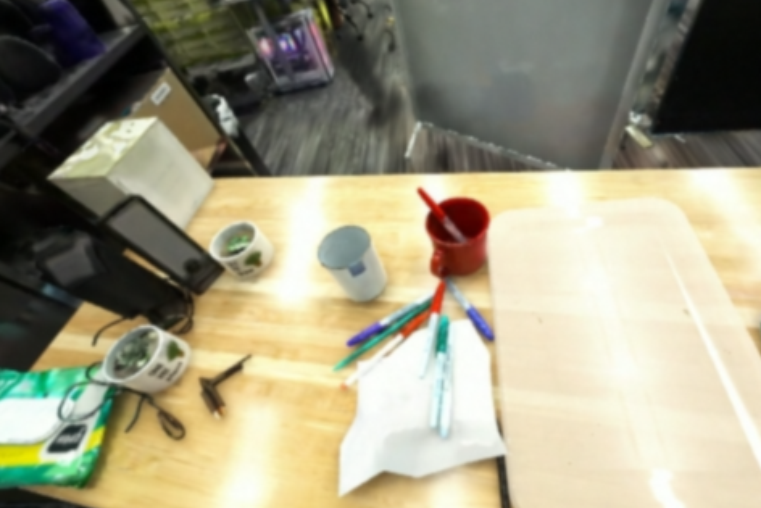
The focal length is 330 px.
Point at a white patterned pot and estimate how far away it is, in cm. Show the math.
Location: (157, 349)
Edges: (114, 345), (178, 377)
Span in the image = √((178 - 114)² + (377 - 345)²) = 72 px
Physical span ≈ 9.6 cm
Distance from the camera = focal length × physical span / span in the image = 330 × 9.6 / 72 = 44.0 cm
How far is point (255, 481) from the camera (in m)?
0.381
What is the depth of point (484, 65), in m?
1.491
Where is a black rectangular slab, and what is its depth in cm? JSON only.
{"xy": [165, 255], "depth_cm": 48.9}
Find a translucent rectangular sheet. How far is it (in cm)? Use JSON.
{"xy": [571, 378], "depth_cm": 36.8}
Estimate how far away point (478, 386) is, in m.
0.390
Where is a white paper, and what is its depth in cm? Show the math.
Location: (399, 395)
Edges: (395, 350), (426, 473)
Span in the image = √((426 - 395)² + (473 - 350)²) = 127 px
Physical span ≈ 15.1 cm
Distance from the camera = focal length × physical span / span in the image = 330 × 15.1 / 127 = 39.2 cm
